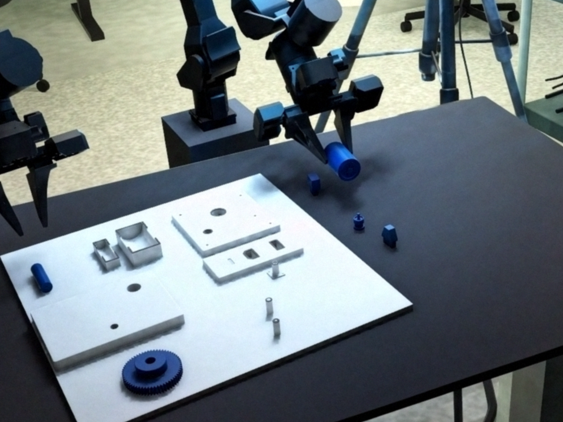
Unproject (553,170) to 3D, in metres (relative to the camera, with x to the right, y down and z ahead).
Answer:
(0.385, -0.058, 1.220)

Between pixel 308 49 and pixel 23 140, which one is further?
pixel 308 49

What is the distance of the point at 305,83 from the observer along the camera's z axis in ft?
3.808

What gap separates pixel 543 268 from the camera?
1019mm

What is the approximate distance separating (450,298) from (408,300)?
4.8 cm

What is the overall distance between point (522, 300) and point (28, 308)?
1.878ft

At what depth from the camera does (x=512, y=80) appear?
179.1 centimetres

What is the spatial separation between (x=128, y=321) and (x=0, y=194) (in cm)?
22.0

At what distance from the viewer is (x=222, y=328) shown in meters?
0.958

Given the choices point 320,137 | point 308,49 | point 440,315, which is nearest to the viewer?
point 440,315

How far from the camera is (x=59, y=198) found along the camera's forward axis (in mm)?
1261

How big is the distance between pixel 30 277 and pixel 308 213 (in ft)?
1.220

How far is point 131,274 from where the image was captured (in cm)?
106.4

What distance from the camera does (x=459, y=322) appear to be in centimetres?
94.4

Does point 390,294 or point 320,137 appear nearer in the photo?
point 390,294

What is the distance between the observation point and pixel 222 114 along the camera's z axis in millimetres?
1421

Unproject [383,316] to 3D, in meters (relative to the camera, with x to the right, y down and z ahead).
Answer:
(0.113, 0.117, 0.955)

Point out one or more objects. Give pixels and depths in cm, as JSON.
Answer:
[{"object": "white task board", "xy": [166, 282], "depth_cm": 104.4}, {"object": "thin blue rod", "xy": [44, 283], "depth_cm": 103.7}, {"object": "light stand", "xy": [443, 10], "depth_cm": 146.1}, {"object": "large blue cylinder", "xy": [339, 162], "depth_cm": 115.8}]
